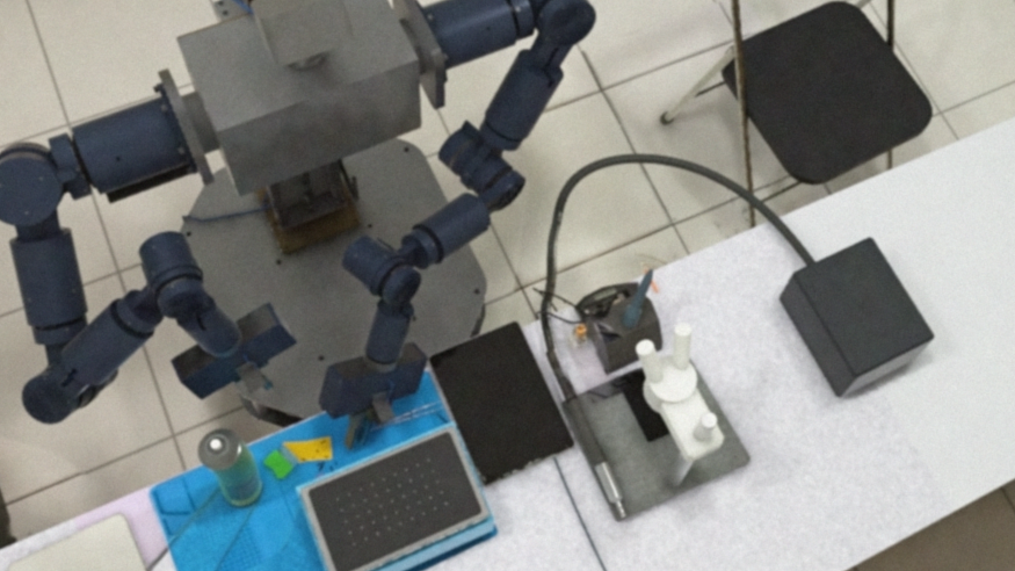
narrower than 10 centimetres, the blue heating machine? no
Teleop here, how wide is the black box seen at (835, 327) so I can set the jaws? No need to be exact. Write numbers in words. twenty centimetres
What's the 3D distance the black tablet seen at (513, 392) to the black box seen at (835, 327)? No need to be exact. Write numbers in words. fifty-five centimetres
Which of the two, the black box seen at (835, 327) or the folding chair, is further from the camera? the folding chair
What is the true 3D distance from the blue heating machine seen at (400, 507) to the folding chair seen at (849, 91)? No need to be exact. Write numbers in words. one hundred forty-nine centimetres
